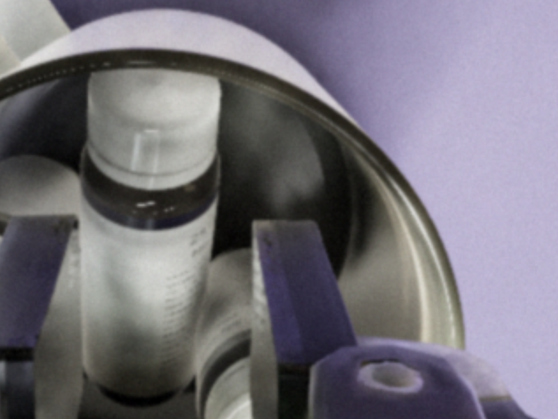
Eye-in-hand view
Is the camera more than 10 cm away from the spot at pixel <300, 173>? Yes.
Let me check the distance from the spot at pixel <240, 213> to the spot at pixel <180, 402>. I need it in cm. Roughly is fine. About 4 cm.
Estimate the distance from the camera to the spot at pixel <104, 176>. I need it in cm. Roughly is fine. About 18 cm.
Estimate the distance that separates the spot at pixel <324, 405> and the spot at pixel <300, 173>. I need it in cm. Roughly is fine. About 16 cm.
